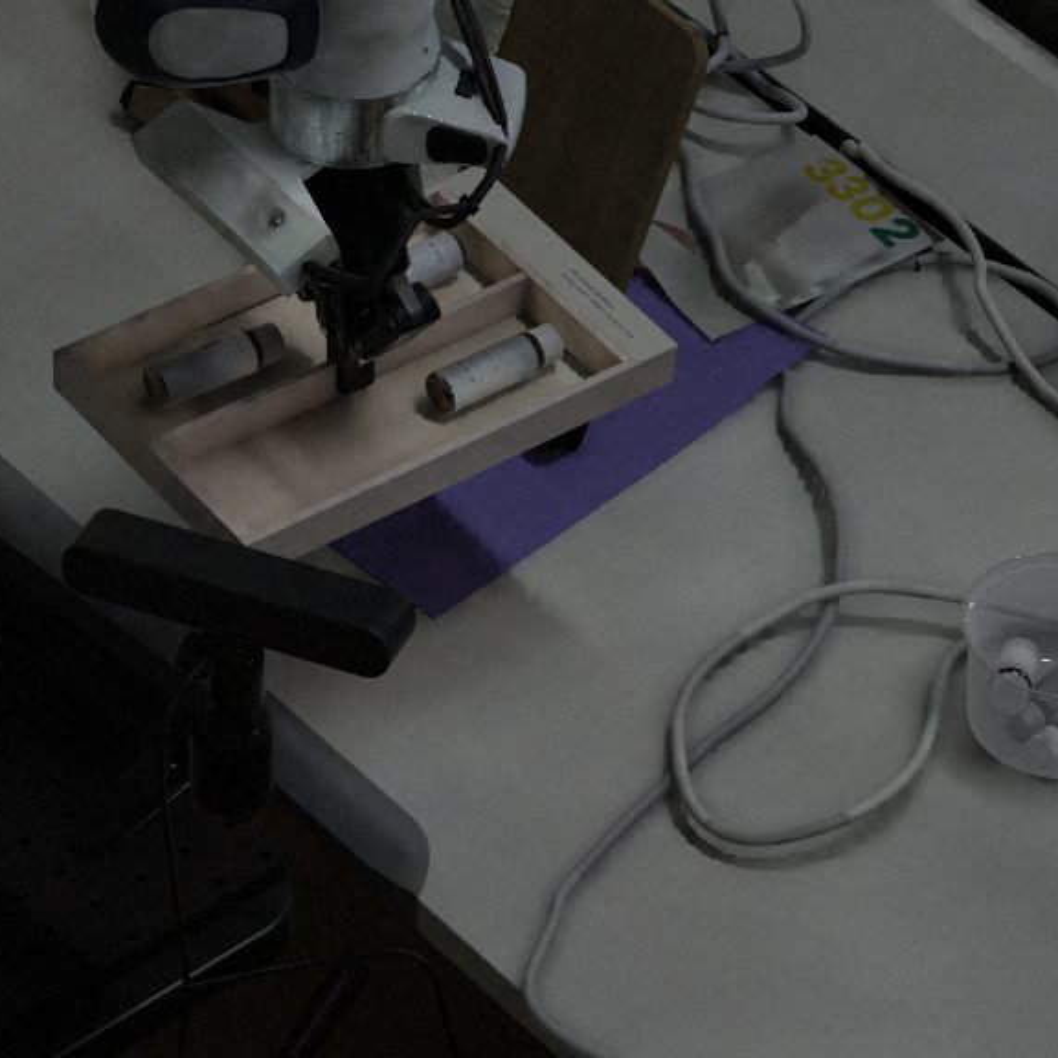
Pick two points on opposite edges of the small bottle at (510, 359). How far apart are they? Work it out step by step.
True size ≈ 8.0 cm
Opposite edges: (428, 398), (559, 337)
Size in the image = √((559 − 428)² + (398 − 337)²) = 145 px
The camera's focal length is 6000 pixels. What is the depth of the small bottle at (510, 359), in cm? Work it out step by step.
Depth = focal length × true size / size in the image = 6000 × 8.0 / 145 = 331.0 cm
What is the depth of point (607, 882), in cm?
320.8
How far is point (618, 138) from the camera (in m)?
3.382
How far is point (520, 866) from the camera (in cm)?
321.4
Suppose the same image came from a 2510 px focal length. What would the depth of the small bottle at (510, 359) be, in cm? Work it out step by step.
Depth = focal length × true size / size in the image = 2510 × 8.0 / 145 = 138.5 cm
